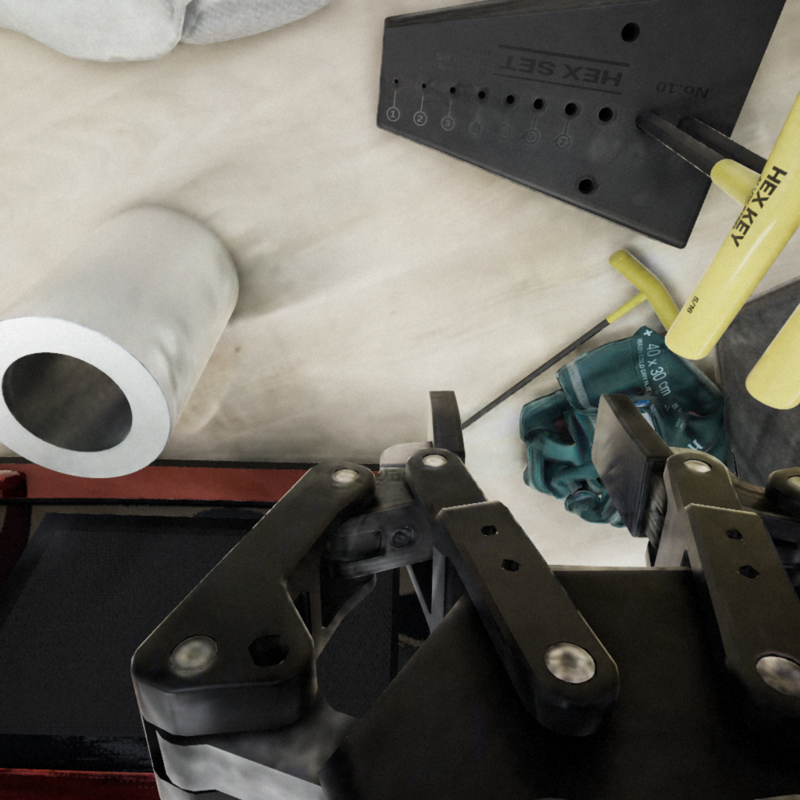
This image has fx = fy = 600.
Q1. For the silver metal cylinder at (162, 302), what's the left/right correction for the gripper?
A1. 16.5 cm left.

Q2. To reach the point at (717, 446), how far do I go left or right, up or down, forward or back?
A2. 20.9 cm right, 15.2 cm down, 26.0 cm forward.

Q3. Tell me the sideways offset of the point at (716, 408) relative to the end effector.
A3. 20.6 cm right.

